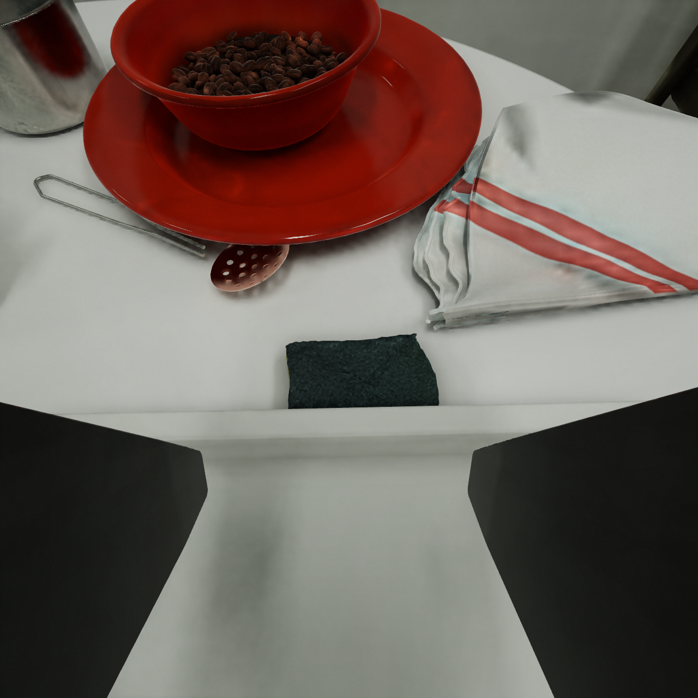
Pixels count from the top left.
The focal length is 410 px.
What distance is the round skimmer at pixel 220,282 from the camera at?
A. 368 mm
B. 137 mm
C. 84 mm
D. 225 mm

D. 225 mm

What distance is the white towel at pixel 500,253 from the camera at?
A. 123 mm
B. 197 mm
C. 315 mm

B. 197 mm

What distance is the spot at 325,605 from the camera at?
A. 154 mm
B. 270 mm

A. 154 mm

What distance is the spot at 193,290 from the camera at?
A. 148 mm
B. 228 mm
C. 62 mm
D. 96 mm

B. 228 mm

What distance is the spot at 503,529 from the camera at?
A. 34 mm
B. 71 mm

B. 71 mm

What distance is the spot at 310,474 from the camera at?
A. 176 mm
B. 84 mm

A. 176 mm

